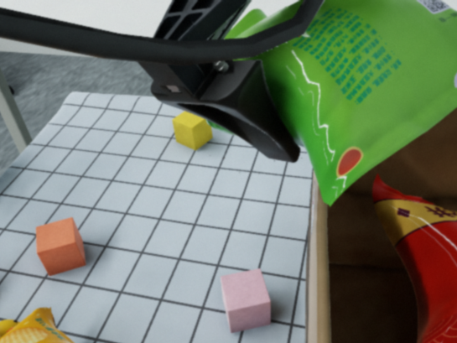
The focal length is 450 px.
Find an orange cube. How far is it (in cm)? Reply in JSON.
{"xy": [56, 248], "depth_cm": 40.9}
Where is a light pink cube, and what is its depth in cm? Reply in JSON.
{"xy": [249, 302], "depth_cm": 35.8}
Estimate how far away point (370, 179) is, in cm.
47.2
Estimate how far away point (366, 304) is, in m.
0.388
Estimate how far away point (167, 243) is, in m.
0.454
